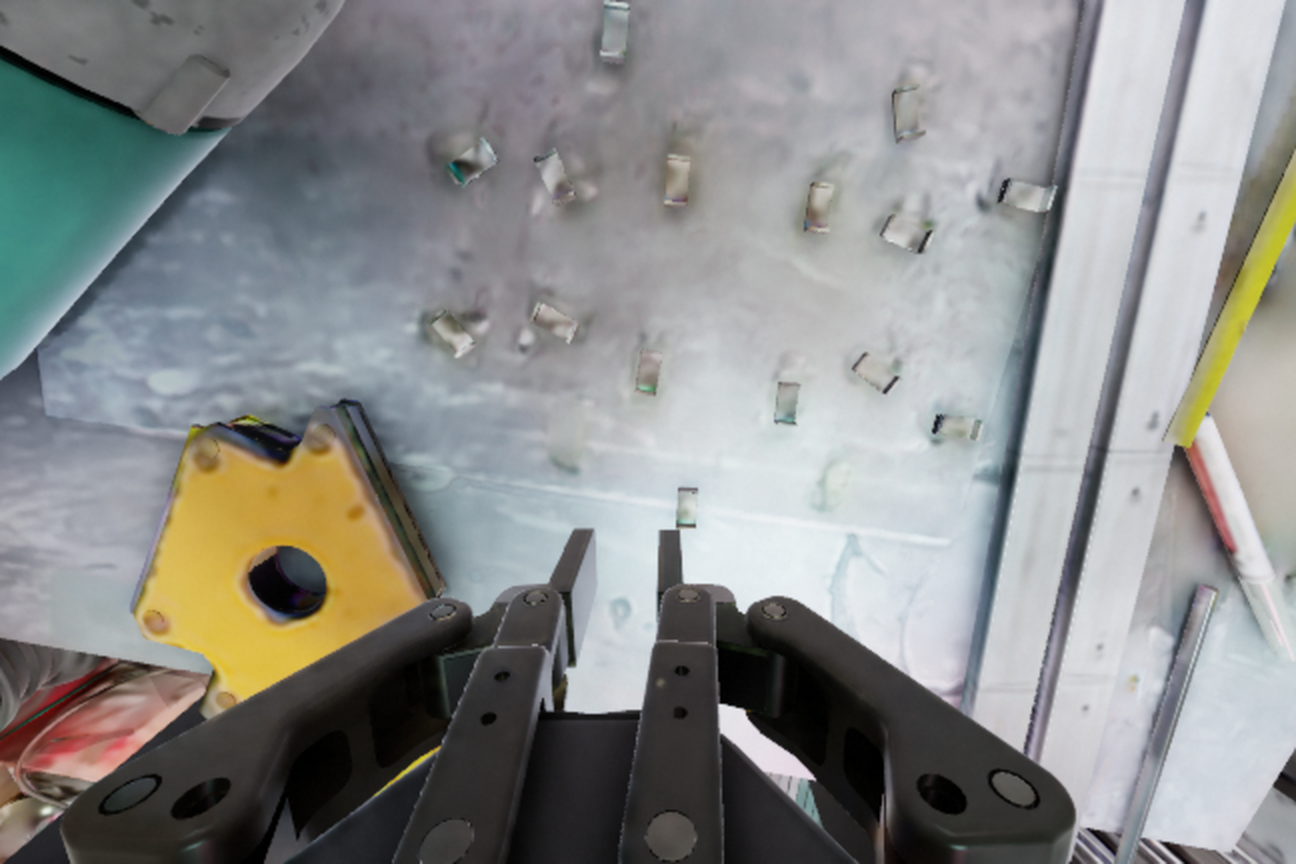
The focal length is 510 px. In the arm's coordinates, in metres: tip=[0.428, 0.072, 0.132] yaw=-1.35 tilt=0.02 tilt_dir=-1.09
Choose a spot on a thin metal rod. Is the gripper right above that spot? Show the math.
Thin metal rod: pixel (1191, 635)
Going straight down, the gripper lands at: (635, 504)
Offset right in the image ≈ 0.239 m
Offset up in the image ≈ -0.061 m
Image right, in the arm's axes = (cos(yaw), sin(yaw)) = (cos(-1.35), sin(-1.35)) = (0.219, -0.976)
Image up, in the arm's axes = (-sin(yaw), cos(yaw)) = (0.976, 0.219)
Move = offset right · image right + offset up · image up = 0.239 · (0.219, -0.976) + (-0.061) · (0.976, 0.219) = (-0.007, -0.247) m
New position = tip + move = (0.428, 0.072) + (-0.007, -0.247) = (0.421, -0.175) m
Length of the move = √((-0.007)² + (-0.247)²) = 0.247 m
Lined up (within 0.02 m)? 0.247 ≥ 0.02, so no
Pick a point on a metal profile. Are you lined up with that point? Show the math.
Metal profile: pixel (1085, 261)
Going straight down, the gripper lands at: (635, 504)
Offset right in the image ≈ 0.159 m
Offset up in the image ≈ 0.092 m
Image right, in the arm's axes = (cos(yaw), sin(yaw)) = (cos(-1.35), sin(-1.35)) = (0.219, -0.976)
Image up, in the arm's axes = (-sin(yaw), cos(yaw)) = (0.976, 0.219)
Move = offset right · image right + offset up · image up = 0.159 · (0.219, -0.976) + 0.092 · (0.976, 0.219) = (0.125, -0.135) m
New position = tip + move = (0.428, 0.072) + (0.125, -0.135) = (0.553, -0.063) m
Length of the move = √(0.125² + (-0.135)²) = 0.184 m
Lined up (within 0.02 m)? 0.184 ≥ 0.02, so no
